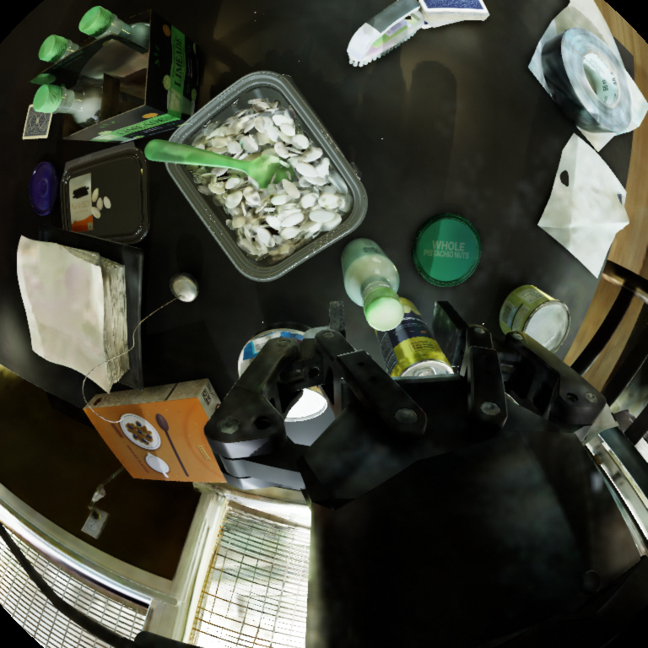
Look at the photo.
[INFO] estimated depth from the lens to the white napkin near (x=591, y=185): 26.2 centimetres
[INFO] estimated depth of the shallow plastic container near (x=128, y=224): 31.3 centimetres
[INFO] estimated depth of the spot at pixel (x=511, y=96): 23.3 centimetres
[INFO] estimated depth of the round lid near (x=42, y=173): 26.8 centimetres
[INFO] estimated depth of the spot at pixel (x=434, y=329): 16.4 centimetres
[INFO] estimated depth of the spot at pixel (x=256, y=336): 30.6 centimetres
